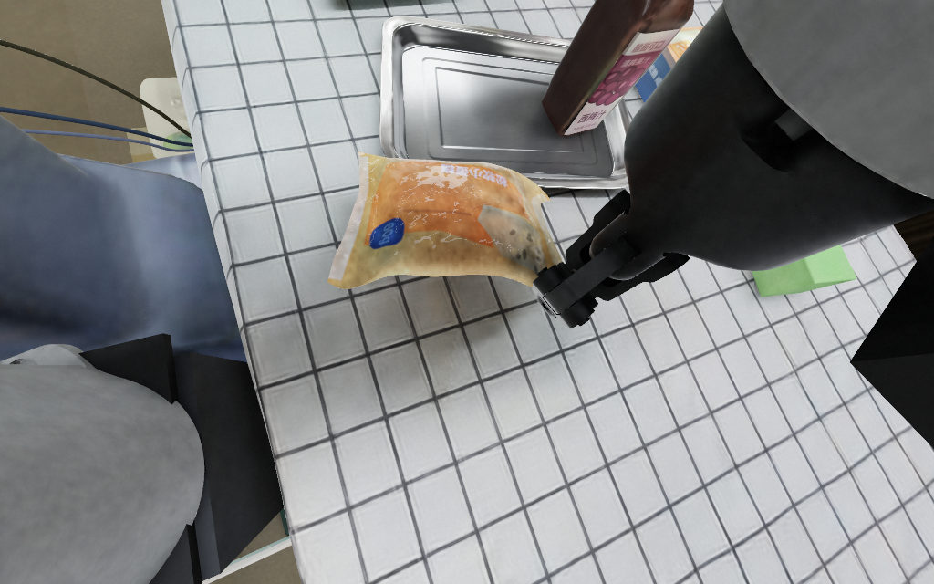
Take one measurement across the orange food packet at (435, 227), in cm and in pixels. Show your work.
Actual size ~ 14.1 cm
Edge pixels: (349, 220), (551, 237)
Size in pixels = sqrt((551 - 349)**2 + (237 - 220)**2) = 203 px
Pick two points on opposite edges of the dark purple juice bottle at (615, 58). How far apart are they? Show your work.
Actual size ~ 6.8 cm
Edge pixels: (579, 29), (640, 79)
Size in pixels = sqrt((640 - 579)**2 + (79 - 29)**2) = 79 px
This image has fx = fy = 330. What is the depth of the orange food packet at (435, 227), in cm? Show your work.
Distance = focal length * actual size / size in pixels = 330 * 14.1 / 203 = 22.9 cm
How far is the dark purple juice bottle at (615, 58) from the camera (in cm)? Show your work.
Distance = focal length * actual size / size in pixels = 330 * 6.8 / 79 = 28.4 cm
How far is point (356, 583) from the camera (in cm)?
21.5
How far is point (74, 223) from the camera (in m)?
0.324
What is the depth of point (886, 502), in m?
0.309
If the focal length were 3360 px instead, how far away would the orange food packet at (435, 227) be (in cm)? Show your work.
Distance = focal length * actual size / size in pixels = 3360 * 14.1 / 203 = 233.4 cm
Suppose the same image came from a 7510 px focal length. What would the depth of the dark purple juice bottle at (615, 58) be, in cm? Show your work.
Distance = focal length * actual size / size in pixels = 7510 * 6.8 / 79 = 646.4 cm
